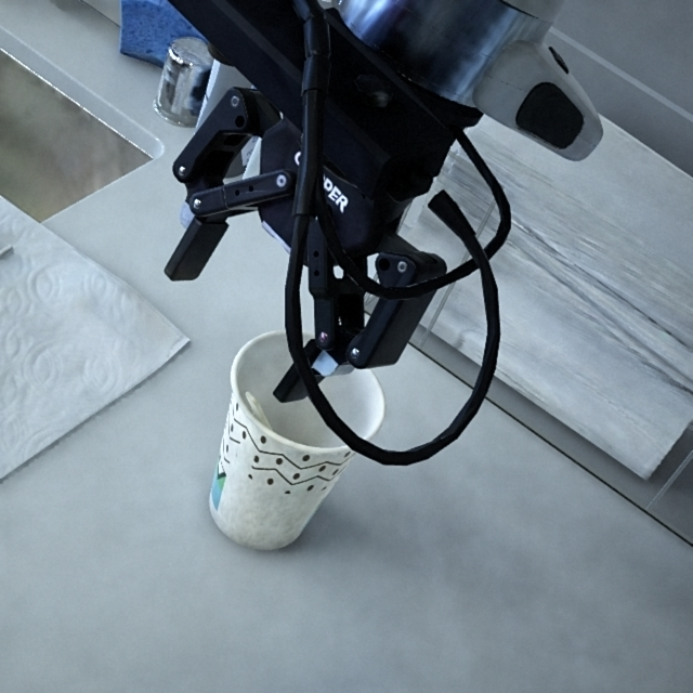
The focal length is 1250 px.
How far is it from the spot at pixel x=203, y=92 over to the spot at pixel x=567, y=299 in centimeters?
=> 34.3
What's the camera depth reading for the spot at pixel x=231, y=416 in centimeters?
=> 69.6
How far from the camera would you say the spot at pixel x=44, y=592 is in centimeters?
=> 68.6
Is it the case that the spot at pixel x=203, y=92 is closer to the camera than the spot at pixel x=565, y=173?
=> no
The spot at pixel x=14, y=533 vs the spot at pixel x=567, y=299, which is nearer the lens?
=> spot at pixel x=14, y=533
Now find how far the spot at pixel x=14, y=533 is from the spot at pixel x=231, y=416. (in centimeters)
=> 14.0
